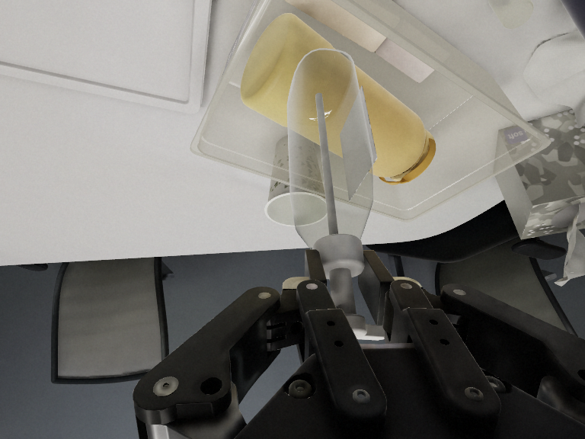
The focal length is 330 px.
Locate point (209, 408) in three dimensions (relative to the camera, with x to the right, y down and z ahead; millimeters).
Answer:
(-19, 45, 77)

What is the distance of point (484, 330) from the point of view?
0.361 feet

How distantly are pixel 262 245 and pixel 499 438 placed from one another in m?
0.73

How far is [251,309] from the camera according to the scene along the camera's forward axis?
0.370 feet

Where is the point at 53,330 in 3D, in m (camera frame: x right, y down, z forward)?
(-0.870, 0.404, 1.189)

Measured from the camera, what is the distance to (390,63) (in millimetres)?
366

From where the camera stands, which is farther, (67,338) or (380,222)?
(67,338)

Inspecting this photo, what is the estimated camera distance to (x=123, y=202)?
609mm

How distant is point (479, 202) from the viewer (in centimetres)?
64.5

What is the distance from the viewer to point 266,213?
1.446 ft

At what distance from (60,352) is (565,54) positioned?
5.127 ft

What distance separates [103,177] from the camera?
0.54 m

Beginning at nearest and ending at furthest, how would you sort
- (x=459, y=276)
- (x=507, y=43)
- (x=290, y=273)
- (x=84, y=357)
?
1. (x=507, y=43)
2. (x=84, y=357)
3. (x=459, y=276)
4. (x=290, y=273)

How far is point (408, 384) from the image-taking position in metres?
0.08

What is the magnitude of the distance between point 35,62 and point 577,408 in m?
0.49

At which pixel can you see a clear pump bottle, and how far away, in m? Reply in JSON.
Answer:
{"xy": [321, 136], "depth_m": 0.170}

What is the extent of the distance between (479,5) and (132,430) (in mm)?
1894

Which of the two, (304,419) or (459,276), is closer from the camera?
(304,419)
